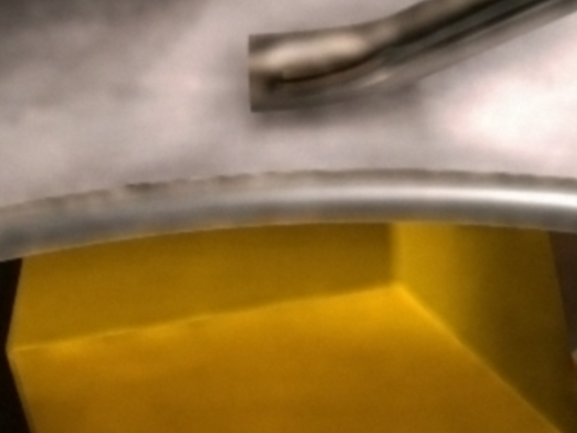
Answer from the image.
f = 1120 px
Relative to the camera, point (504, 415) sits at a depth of 7.3 cm.
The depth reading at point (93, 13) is 6.5 cm.
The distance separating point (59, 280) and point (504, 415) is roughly 3.0 cm.
